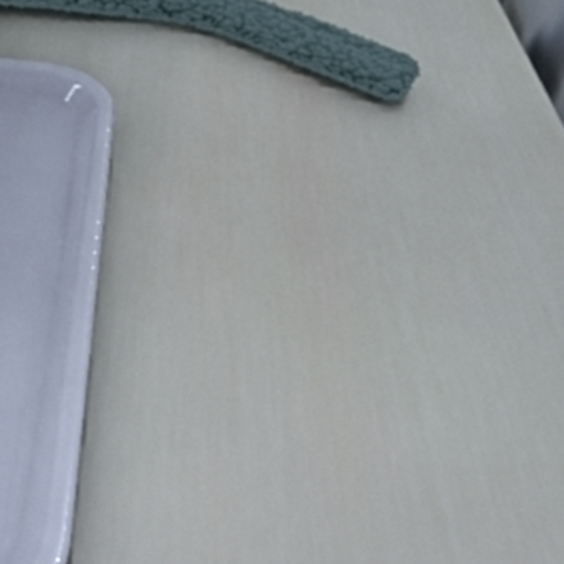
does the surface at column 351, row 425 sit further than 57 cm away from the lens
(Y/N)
N.
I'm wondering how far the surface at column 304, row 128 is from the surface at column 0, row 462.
About 22 cm.
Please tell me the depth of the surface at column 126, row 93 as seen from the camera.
About 38 cm.
